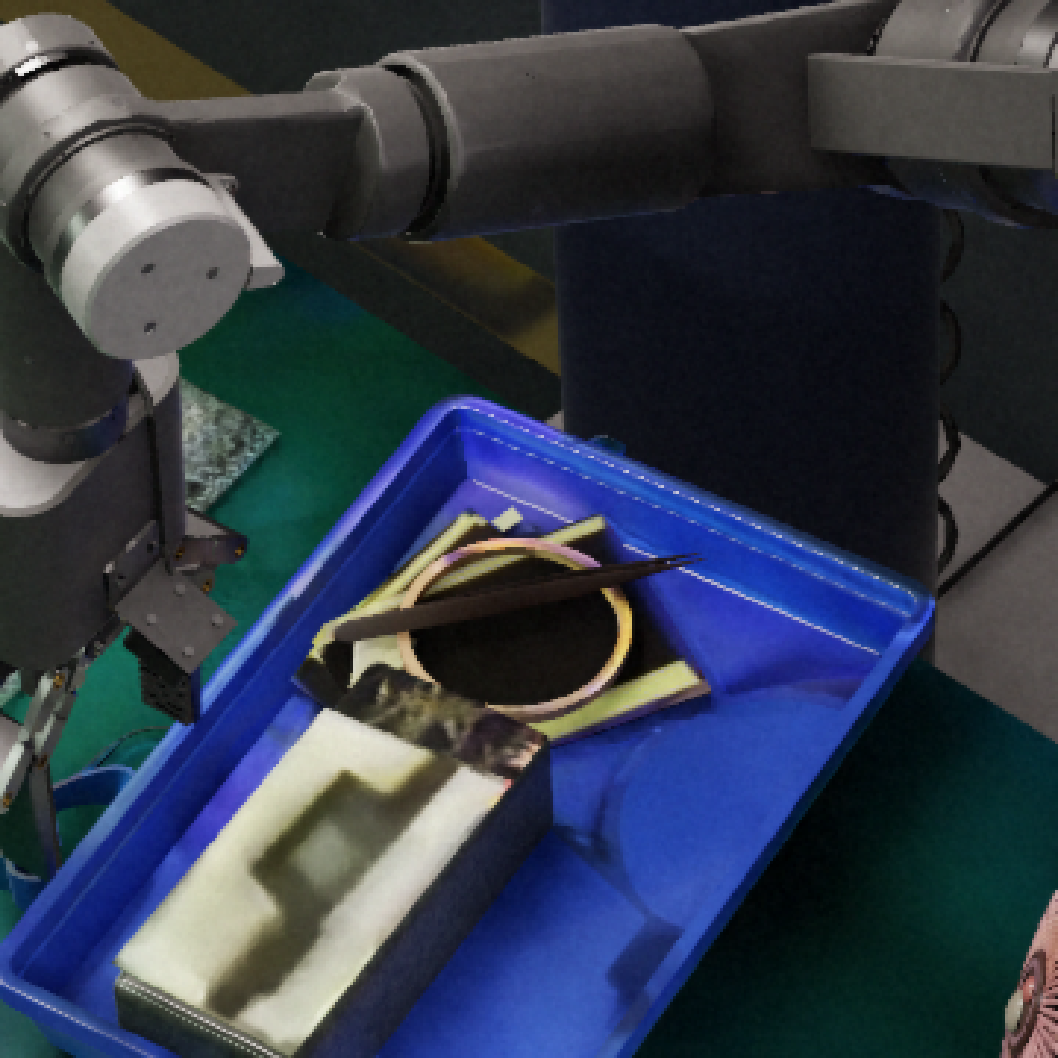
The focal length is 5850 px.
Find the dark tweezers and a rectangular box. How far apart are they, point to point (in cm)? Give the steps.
Dark tweezers: pixel (542, 592), depth ~ 212.0 cm
Rectangular box: pixel (368, 806), depth ~ 202.5 cm
Difference across the image ~ 9.9 cm
Depth difference = 212.0 - 202.5 = 9.5 cm
Distance = sqrt(difference across the image**2 + depth difference**2) = sqrt(9.9**2 + 9.5**2) = 13.7 cm
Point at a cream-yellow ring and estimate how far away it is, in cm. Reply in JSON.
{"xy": [495, 551], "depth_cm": 214.7}
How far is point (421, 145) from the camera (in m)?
1.785
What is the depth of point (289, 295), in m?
2.282
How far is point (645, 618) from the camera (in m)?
2.129
